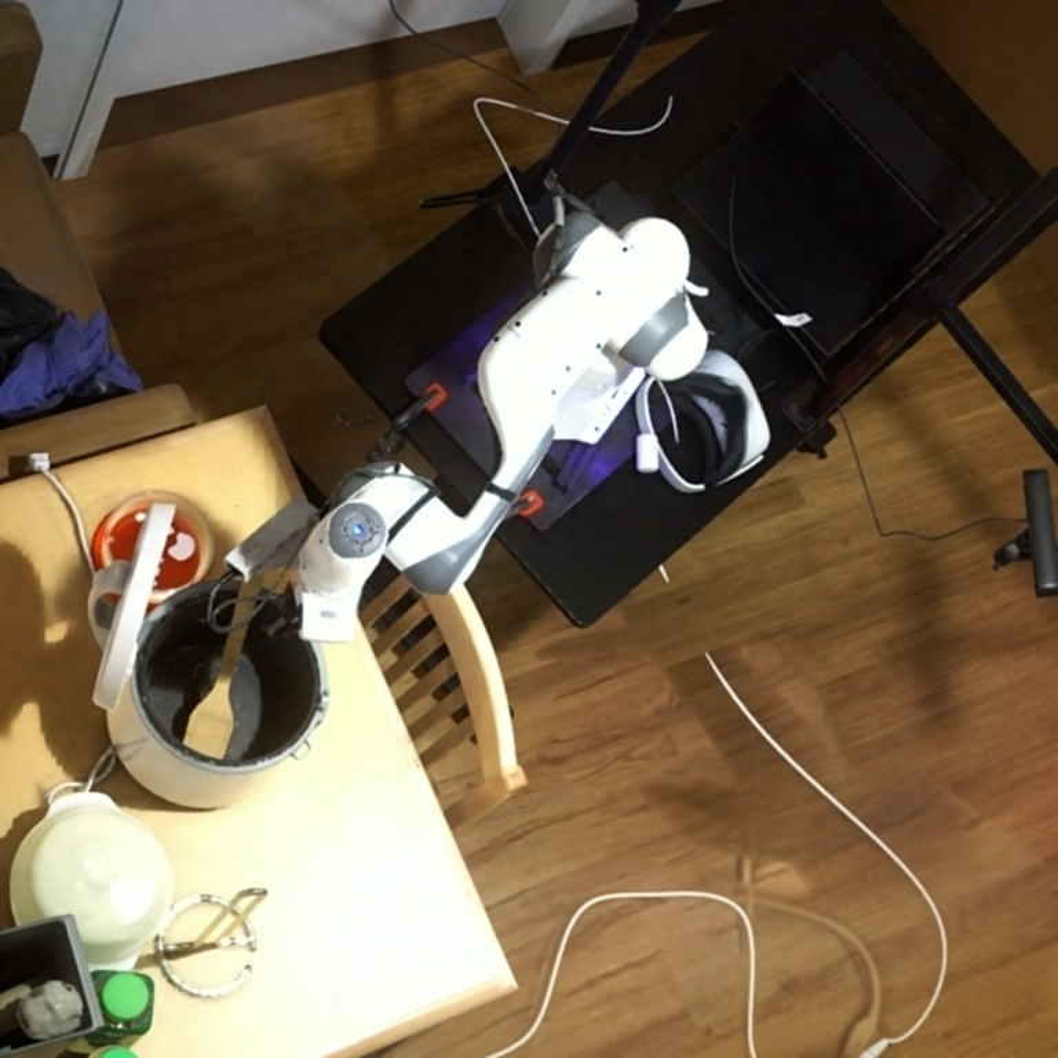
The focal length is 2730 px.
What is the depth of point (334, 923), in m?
3.669
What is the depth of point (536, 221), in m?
4.197
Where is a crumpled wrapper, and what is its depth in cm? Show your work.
Position in the image: (46, 1022)
Edge pixels: (19, 1020), (81, 999)
Span in the image = sqrt((81 - 19)**2 + (1020 - 999)**2) = 65 px
Actual span ~ 7.4 cm
Distance = focal length * actual span / span in the image = 2730 * 7.4 / 65 = 310.8 cm
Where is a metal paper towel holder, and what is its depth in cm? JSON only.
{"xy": [174, 909], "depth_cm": 359.6}
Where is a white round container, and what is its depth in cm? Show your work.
Position in the image: (62, 849)
Edge pixels: (23, 839), (164, 922)
Span in the image = sqrt((164 - 23)**2 + (922 - 839)**2) = 164 px
Actual span ~ 20.8 cm
Distance = focal length * actual span / span in the image = 2730 * 20.8 / 164 = 346.2 cm
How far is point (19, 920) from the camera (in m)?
3.450
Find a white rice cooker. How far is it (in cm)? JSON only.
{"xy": [115, 695], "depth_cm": 328.8}
